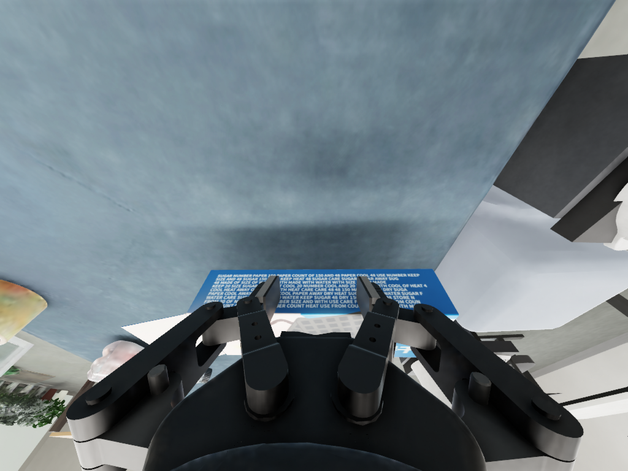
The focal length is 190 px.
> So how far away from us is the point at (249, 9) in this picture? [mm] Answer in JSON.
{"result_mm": 108}
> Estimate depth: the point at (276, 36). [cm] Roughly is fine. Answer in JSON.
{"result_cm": 12}
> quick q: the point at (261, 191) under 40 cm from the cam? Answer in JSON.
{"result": true}
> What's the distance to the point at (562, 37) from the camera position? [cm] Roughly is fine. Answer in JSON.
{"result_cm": 12}
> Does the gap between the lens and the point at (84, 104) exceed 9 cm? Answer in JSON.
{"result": true}
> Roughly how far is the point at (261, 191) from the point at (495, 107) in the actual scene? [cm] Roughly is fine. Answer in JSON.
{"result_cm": 20}
